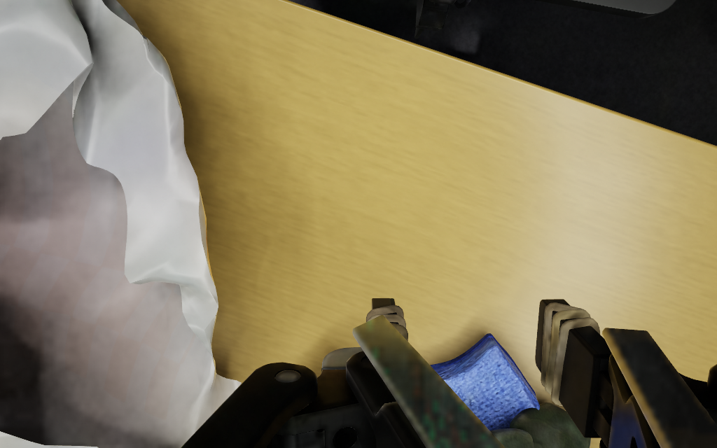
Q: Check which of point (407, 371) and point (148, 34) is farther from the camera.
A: Point (148, 34)
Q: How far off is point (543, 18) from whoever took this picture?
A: About 130.7 centimetres
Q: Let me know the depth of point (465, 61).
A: About 36.6 centimetres
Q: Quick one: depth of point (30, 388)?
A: About 41.0 centimetres
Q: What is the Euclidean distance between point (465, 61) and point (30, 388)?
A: About 39.2 centimetres
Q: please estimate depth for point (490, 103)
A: About 37.1 centimetres
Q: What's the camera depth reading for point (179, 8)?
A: About 36.3 centimetres
